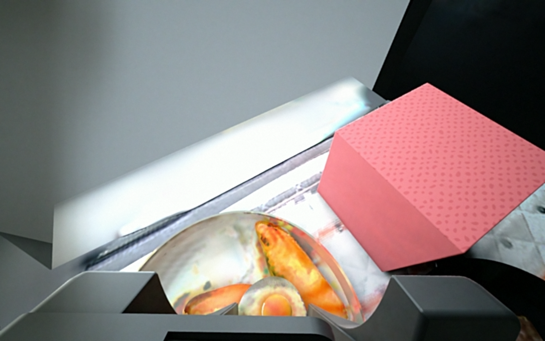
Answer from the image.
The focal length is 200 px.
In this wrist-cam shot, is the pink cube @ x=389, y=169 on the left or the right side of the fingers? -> For the pink cube @ x=389, y=169, it's right.
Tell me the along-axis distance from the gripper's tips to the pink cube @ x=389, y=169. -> The pink cube @ x=389, y=169 is 16 mm ahead.
